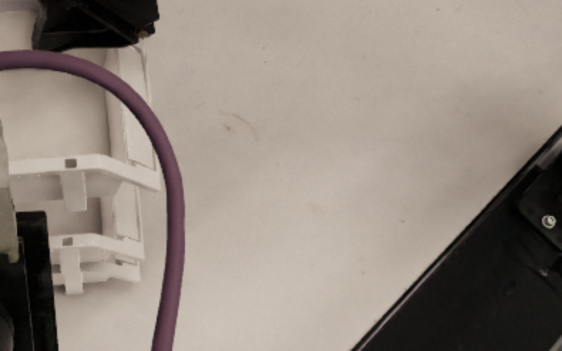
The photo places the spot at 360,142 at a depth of 81.4 centimetres.
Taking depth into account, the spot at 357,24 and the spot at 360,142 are 13.9 centimetres apart.
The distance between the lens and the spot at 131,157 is 50.8 centimetres.
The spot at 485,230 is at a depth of 81.6 centimetres.
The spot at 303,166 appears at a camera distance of 79.0 centimetres.
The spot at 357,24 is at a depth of 86.6 centimetres.
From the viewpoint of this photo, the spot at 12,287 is 38.4 centimetres away.
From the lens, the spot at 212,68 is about 80.5 centimetres away.
